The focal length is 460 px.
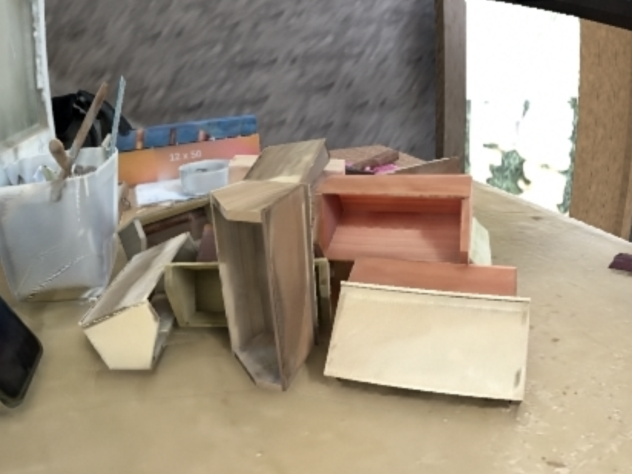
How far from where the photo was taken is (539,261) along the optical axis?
433 mm

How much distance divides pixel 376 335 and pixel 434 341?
0.036 metres

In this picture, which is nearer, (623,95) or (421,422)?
(421,422)

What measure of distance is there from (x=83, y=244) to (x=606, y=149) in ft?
5.160

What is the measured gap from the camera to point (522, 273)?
0.412m

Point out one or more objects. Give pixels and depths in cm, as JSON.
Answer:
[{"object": "red box", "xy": [396, 201], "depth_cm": 39.0}, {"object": "brown wooden box", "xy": [270, 264], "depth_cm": 25.1}, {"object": "pale wooden box", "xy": [413, 347], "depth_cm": 26.9}]

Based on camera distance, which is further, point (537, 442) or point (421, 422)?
point (421, 422)

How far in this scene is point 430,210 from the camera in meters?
0.385

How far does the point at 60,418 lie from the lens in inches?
10.17

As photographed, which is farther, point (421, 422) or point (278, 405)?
point (278, 405)

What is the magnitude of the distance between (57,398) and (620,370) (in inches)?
15.42

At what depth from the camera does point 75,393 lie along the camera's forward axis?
28.3cm

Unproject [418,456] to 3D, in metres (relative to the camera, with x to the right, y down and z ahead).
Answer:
(0.053, 0.120, 0.228)

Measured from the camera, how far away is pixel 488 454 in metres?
0.221

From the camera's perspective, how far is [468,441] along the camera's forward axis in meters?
0.233

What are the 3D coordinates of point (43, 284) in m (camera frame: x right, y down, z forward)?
(-0.261, 0.049, 0.389)

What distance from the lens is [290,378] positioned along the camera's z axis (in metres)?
0.293

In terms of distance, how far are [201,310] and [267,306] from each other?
77 millimetres
